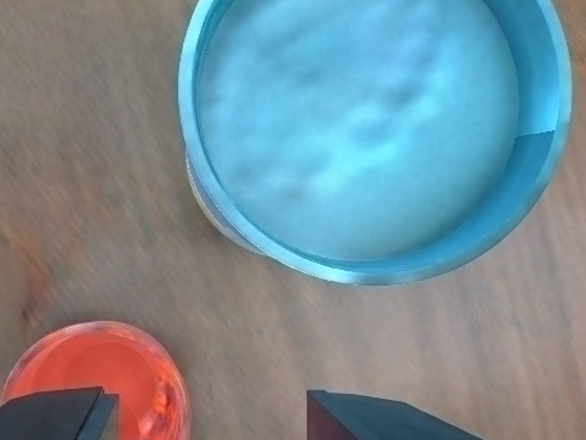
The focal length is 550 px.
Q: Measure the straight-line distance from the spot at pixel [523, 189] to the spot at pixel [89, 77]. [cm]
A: 12.2
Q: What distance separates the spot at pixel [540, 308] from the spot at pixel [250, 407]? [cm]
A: 9.3
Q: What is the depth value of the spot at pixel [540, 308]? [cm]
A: 18.5
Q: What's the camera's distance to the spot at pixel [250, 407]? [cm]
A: 16.8
